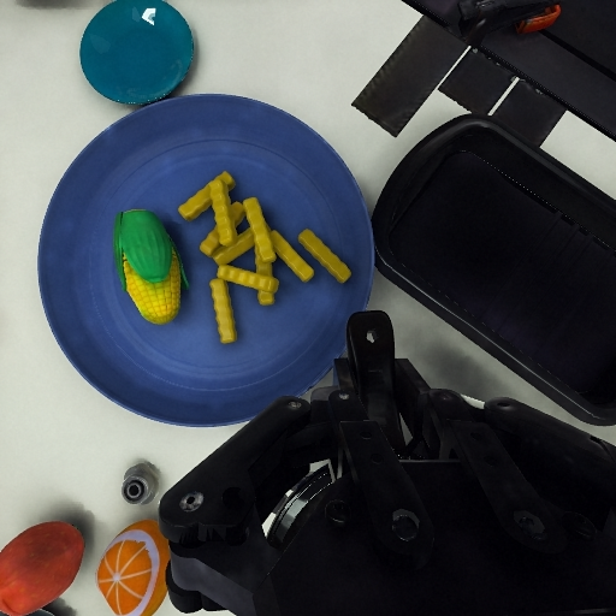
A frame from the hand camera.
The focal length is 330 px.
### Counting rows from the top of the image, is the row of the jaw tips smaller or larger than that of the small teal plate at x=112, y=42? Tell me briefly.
The row number is larger for the jaw tips.

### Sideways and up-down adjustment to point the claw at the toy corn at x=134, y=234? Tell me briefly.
That's 0.155 m left and 0.066 m up.

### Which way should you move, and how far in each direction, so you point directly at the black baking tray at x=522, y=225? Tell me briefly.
Go 0.147 m right and 0.071 m up.

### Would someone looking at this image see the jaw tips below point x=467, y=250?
Yes.

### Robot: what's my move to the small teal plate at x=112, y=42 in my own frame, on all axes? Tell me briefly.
About 0.207 m left, 0.228 m up and 0.188 m forward.

